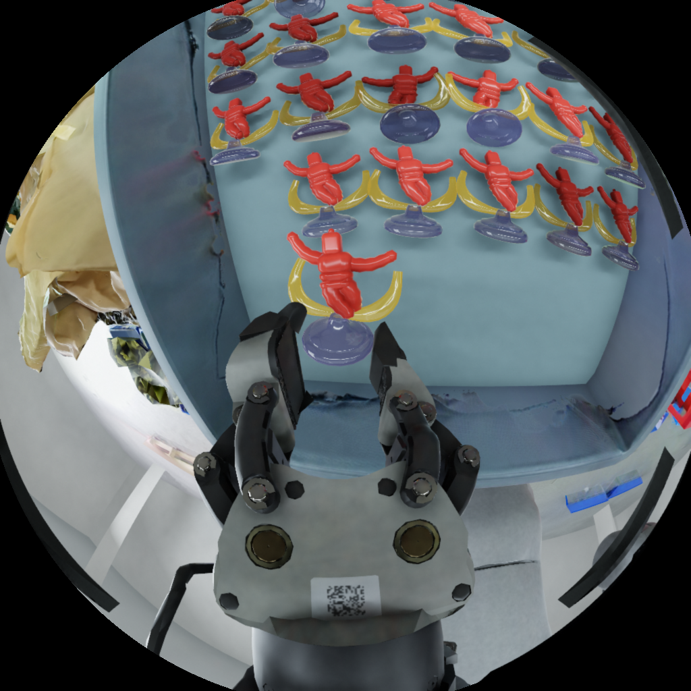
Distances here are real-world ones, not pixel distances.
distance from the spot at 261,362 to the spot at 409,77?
0.189 m
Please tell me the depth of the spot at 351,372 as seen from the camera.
About 0.244 m.
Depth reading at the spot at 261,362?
Its depth is about 0.083 m.
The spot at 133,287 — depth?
Roughly 0.113 m.
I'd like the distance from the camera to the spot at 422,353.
I'd estimate 0.214 m.
